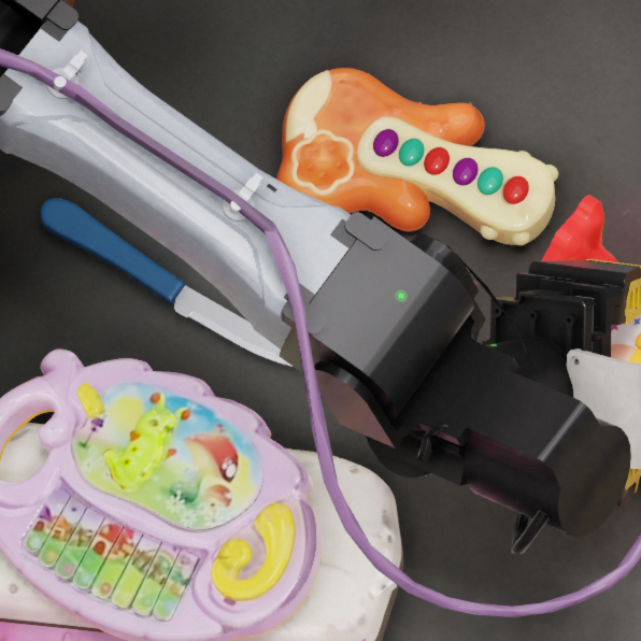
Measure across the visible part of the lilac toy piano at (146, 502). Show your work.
Actual size ≈ 14.0 cm
Edge pixels: (78, 618), (212, 393)
Apparent size = sqrt((212 - 78)^2 + (618 - 393)^2) = 262 px
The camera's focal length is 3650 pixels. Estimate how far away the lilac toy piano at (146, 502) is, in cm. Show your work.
Depth = focal length * actual size / apparent size = 3650 * 14.0 / 262 = 195.0 cm
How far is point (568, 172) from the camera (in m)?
2.08
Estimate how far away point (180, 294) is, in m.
2.05
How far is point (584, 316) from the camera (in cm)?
183.0
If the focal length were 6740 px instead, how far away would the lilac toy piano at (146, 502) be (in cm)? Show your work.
Depth = focal length * actual size / apparent size = 6740 * 14.0 / 262 = 360.2 cm
